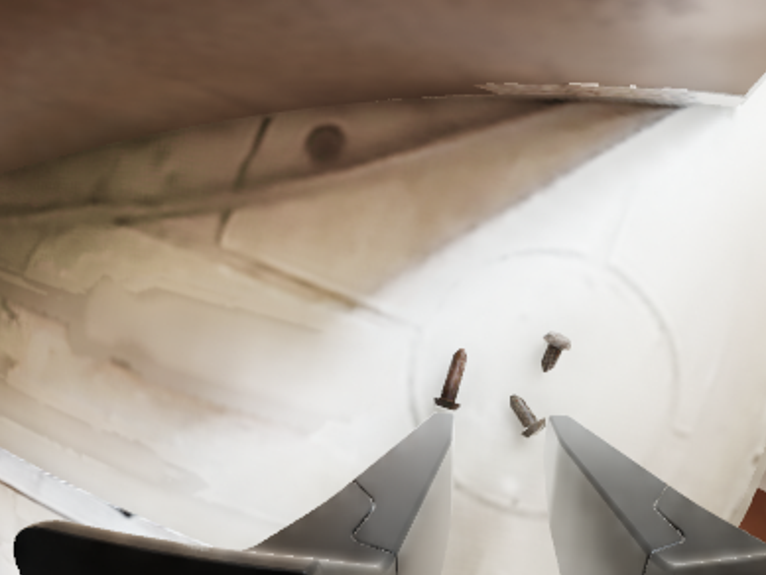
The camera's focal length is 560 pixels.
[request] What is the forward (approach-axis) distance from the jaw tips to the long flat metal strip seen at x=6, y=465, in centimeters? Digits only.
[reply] 1.7
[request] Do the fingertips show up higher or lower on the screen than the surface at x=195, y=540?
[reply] higher
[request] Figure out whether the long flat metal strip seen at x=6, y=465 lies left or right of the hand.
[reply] left
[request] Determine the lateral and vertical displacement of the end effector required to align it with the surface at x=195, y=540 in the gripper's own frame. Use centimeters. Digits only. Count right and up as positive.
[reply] (-8.3, -4.4)
